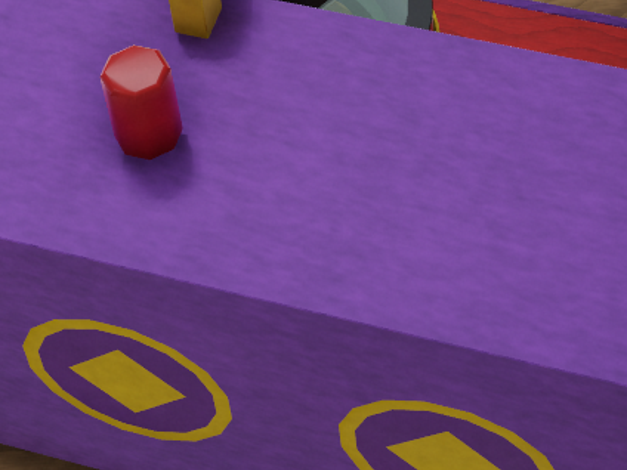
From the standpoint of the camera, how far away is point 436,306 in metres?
0.465

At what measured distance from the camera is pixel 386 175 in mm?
485

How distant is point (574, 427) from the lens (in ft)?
1.550

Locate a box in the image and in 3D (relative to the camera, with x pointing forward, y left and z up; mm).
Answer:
(206, 300), at (477, 24, -15)

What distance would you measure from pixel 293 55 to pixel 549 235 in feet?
0.259

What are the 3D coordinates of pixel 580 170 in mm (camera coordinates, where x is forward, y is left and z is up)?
(482, -60, 15)

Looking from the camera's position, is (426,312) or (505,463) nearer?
(426,312)

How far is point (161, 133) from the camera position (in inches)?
19.18

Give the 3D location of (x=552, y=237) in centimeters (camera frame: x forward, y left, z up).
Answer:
(47.3, -5.3, 0.0)

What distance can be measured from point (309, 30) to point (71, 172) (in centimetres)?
6.8

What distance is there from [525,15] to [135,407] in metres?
0.199

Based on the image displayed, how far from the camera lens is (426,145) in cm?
48.9

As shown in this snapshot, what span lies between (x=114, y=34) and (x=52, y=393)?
0.313 feet

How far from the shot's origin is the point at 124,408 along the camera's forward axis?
1.760ft

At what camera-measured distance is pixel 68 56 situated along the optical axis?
0.511m

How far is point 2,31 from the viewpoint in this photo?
1.698ft
